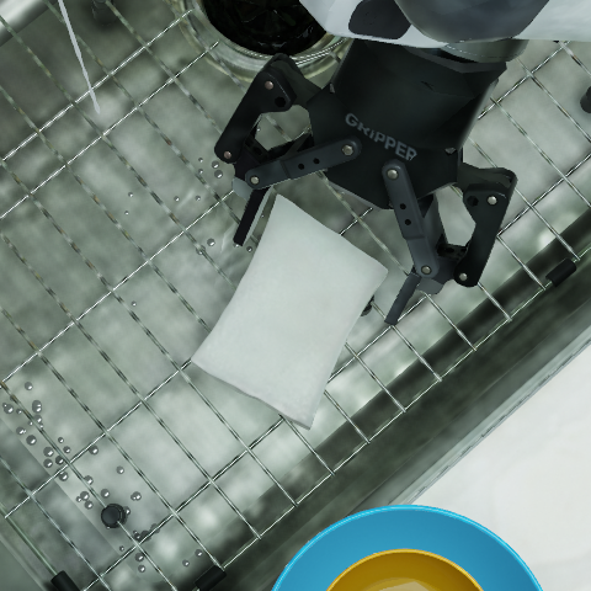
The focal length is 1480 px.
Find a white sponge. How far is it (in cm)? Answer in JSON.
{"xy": [272, 319], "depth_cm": 82.4}
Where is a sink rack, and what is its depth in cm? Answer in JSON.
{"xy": [559, 273], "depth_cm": 85.5}
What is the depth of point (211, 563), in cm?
84.7
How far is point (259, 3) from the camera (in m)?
0.94
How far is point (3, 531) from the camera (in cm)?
82.3
